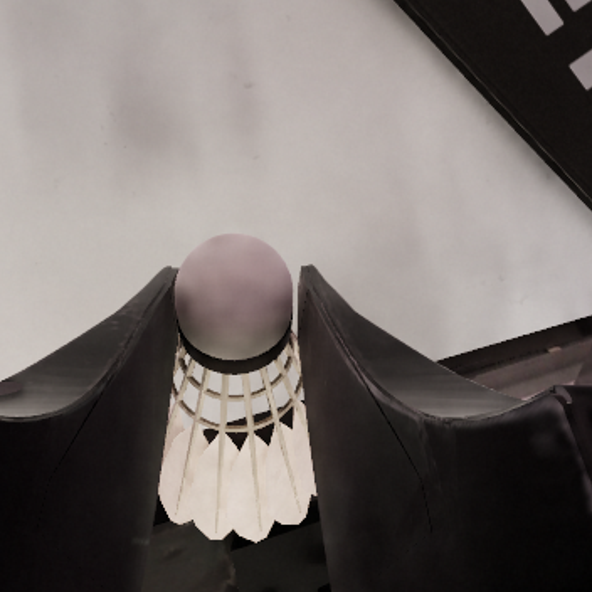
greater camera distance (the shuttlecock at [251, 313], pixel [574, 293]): pixel [574, 293]
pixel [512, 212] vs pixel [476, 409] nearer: pixel [476, 409]
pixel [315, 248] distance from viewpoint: 26 cm
